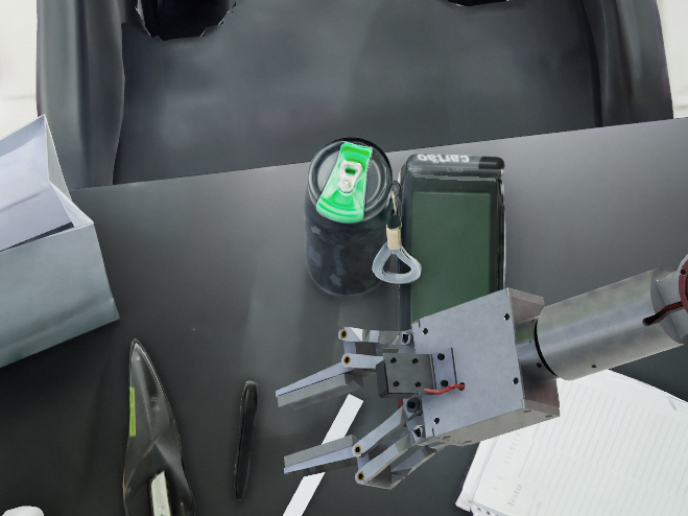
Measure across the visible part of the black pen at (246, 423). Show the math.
Real span: about 9.7 cm
Edge pixels: (237, 499), (252, 381)
Span in the image = sqrt((252 - 237)^2 + (499 - 381)^2) = 119 px
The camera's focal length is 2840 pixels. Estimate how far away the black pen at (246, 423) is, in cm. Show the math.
Depth = focal length * real span / span in the image = 2840 * 9.7 / 119 = 231.5 cm
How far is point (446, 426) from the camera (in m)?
1.84
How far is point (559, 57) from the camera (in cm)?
271.5
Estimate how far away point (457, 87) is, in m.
2.71
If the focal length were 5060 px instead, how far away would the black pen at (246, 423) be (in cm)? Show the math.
Depth = focal length * real span / span in the image = 5060 * 9.7 / 119 = 412.5 cm
